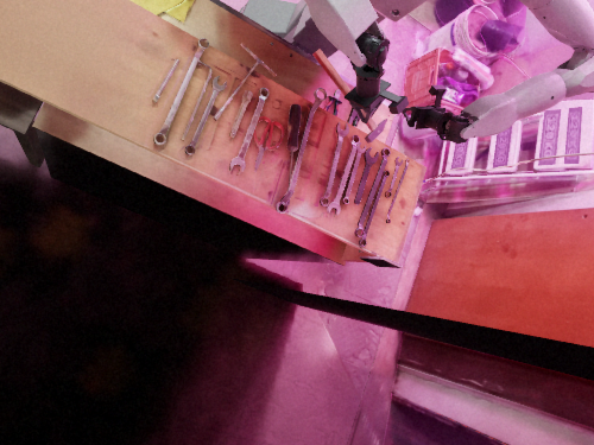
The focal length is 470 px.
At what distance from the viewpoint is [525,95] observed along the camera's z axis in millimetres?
1403

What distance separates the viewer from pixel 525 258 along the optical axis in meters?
2.391

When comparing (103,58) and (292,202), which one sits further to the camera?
(292,202)

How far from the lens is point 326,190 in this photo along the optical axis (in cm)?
127.2

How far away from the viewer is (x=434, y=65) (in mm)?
2826

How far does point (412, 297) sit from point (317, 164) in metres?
1.905

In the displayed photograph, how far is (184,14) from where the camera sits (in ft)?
4.660

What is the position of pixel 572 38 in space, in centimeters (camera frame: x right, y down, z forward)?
(77.2, -52.1, 137.6)

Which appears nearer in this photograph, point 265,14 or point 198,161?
point 198,161

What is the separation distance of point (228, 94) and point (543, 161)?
1915 millimetres

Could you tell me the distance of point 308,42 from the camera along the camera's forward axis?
1.818 metres

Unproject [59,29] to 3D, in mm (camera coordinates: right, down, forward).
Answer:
(-531, -434, 1013)

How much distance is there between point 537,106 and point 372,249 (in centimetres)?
64.2

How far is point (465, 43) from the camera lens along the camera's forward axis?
2.816 m

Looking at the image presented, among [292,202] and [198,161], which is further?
[292,202]

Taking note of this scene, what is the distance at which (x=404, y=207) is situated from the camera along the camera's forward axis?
140.0 cm

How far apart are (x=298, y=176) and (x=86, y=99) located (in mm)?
552
